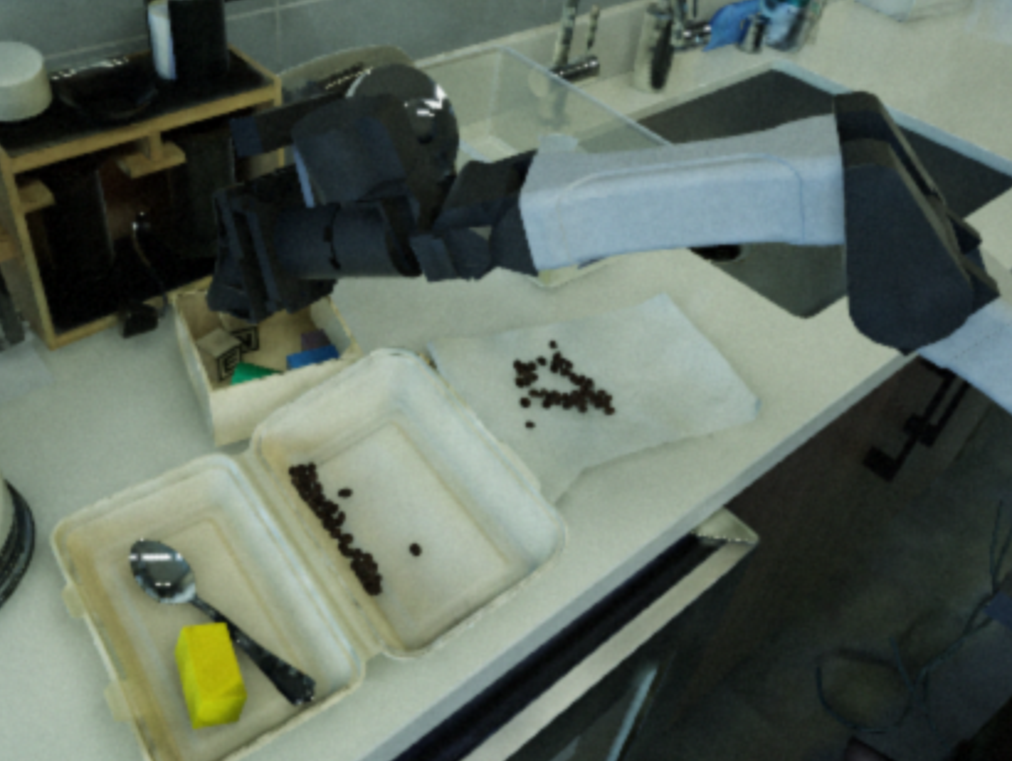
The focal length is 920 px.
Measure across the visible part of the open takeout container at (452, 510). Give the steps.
True span ≈ 30.8 cm
Edge pixels: (106, 664), (503, 441)
Apparent span = √((503 − 106)² + (664 − 441)²) = 455 px
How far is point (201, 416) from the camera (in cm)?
78.4
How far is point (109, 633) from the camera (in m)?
0.60
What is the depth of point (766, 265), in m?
1.31
